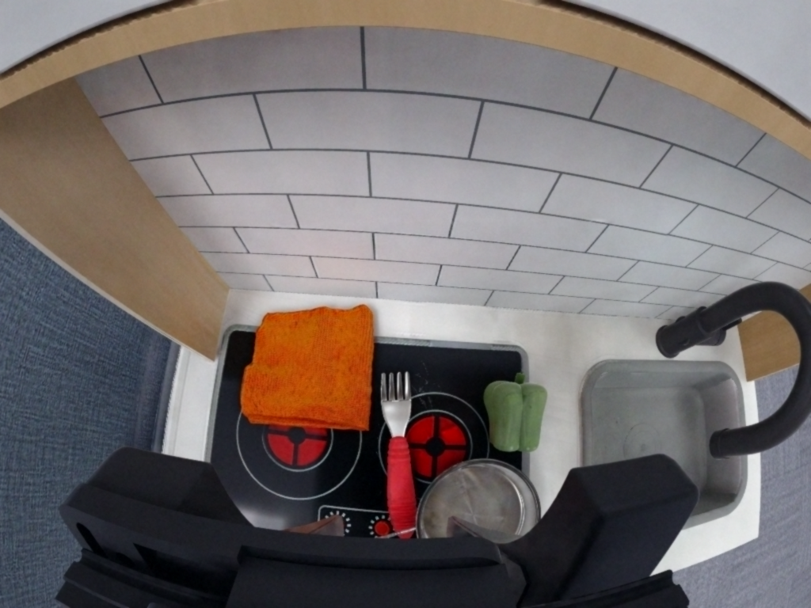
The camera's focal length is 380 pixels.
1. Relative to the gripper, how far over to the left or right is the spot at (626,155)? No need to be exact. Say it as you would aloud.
right by eleven centimetres
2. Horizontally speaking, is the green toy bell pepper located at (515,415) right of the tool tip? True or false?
true
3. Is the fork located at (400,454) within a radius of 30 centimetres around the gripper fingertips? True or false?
true
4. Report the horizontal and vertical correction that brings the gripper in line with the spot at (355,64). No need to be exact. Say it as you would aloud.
left by one centimetre, up by eighteen centimetres
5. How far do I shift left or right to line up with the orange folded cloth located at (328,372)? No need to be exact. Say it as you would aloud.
left by six centimetres
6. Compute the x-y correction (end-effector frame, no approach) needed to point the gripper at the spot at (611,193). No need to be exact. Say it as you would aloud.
right by twelve centimetres, up by thirteen centimetres
